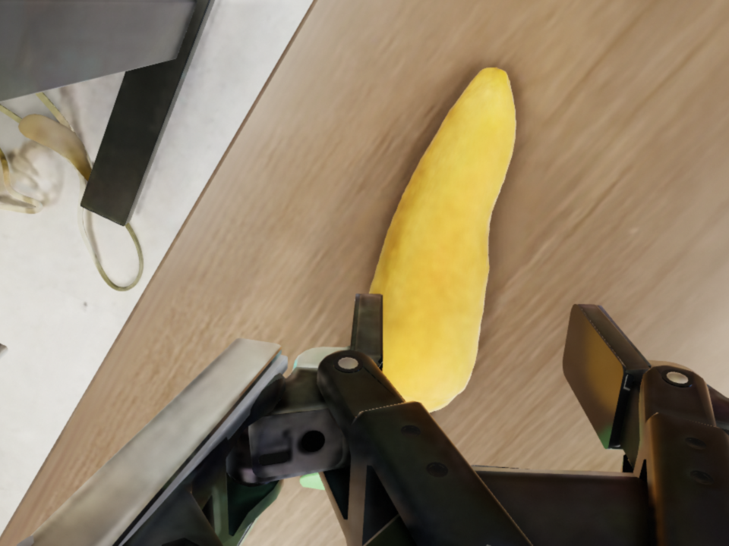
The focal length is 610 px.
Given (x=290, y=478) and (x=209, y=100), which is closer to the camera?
(x=290, y=478)

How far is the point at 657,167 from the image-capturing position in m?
0.193

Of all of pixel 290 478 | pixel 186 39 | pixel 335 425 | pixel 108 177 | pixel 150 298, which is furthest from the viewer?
pixel 108 177

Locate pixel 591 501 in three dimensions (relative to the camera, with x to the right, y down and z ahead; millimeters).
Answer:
(35, 35, 92)

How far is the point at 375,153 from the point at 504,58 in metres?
0.048

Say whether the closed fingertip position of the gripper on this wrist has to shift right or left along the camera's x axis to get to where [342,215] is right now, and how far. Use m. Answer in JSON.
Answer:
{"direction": "left", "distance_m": 0.038}

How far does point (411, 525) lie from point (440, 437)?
0.015m

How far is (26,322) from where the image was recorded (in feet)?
3.463

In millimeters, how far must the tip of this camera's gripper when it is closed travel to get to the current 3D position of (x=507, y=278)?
44

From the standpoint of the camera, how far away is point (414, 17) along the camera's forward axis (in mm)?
177

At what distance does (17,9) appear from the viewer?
1.362 feet

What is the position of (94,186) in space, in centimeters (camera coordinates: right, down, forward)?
(-38.9, -12.5, 88.7)

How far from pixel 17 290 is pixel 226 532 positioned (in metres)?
1.081

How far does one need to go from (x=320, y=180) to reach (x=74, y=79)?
1.474 feet

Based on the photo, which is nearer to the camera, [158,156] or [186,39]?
[186,39]

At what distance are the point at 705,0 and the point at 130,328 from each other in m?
0.213

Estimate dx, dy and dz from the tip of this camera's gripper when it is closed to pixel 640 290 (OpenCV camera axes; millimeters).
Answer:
(65, -8, 38)

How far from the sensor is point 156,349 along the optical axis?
22.5cm

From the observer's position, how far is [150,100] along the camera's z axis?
834 mm

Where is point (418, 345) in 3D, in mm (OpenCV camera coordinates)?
(16, 22, 182)

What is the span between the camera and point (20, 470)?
3.907ft

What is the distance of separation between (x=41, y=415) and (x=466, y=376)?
1155mm

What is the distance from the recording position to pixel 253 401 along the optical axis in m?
0.108

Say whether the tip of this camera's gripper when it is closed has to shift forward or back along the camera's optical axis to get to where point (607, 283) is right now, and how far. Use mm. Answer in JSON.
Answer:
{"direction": "forward", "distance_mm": 38}

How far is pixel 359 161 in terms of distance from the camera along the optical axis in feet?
0.639

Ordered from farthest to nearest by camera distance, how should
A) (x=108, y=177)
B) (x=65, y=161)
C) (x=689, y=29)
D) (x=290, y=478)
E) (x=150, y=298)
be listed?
(x=65, y=161) → (x=108, y=177) → (x=290, y=478) → (x=150, y=298) → (x=689, y=29)

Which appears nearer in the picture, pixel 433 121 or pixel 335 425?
pixel 335 425
